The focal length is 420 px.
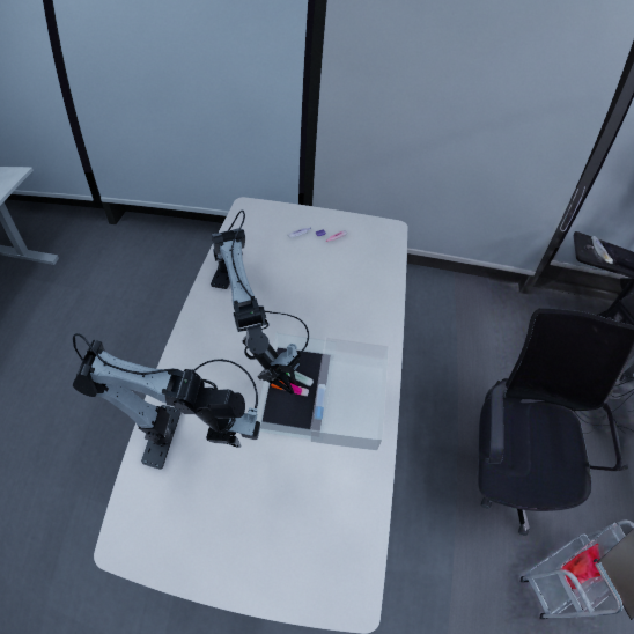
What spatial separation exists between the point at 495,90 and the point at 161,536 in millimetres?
2147

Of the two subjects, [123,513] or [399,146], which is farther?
[399,146]

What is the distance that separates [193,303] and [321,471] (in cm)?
75.5

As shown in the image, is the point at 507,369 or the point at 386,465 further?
the point at 507,369

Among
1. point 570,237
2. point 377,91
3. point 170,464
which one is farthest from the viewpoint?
point 570,237

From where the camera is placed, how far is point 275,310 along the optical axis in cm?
150.4

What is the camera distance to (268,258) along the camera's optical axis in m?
1.658

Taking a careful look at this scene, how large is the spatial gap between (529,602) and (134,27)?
11.009ft

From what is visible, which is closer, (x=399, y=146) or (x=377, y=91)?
(x=377, y=91)

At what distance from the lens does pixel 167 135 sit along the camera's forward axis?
2144 mm

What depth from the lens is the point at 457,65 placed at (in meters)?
1.569

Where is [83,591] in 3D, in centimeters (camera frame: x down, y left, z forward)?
(124.9, 108.2, 144.5)

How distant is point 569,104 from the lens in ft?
5.109

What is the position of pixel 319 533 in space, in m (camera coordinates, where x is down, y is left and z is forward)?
(0.590, 0.001, 1.048)

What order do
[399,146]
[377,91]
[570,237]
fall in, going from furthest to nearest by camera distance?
[570,237] → [399,146] → [377,91]

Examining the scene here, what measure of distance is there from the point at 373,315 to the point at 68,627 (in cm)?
196.2

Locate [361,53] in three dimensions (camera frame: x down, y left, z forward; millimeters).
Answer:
(-1172, -181, 1623)

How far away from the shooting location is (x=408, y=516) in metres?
1.766

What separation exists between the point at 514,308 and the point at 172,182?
2312 millimetres

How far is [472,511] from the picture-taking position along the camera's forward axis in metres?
1.770

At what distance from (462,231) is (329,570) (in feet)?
6.400

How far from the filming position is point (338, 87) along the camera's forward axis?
1.778m

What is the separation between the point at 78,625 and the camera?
134.1cm
